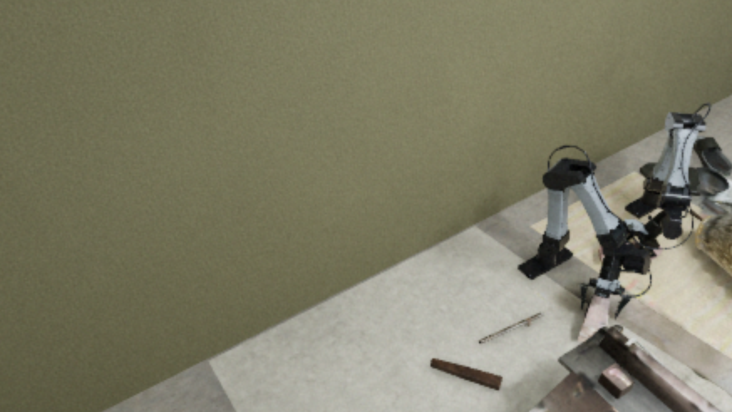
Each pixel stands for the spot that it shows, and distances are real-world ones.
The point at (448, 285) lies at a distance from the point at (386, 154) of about 1.7 feet.
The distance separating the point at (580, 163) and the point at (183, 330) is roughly 4.2 feet.
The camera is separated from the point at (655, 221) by 6.2 feet.
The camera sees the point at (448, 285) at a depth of 6.3 feet.
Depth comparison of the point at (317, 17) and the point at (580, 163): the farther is the point at (580, 163).
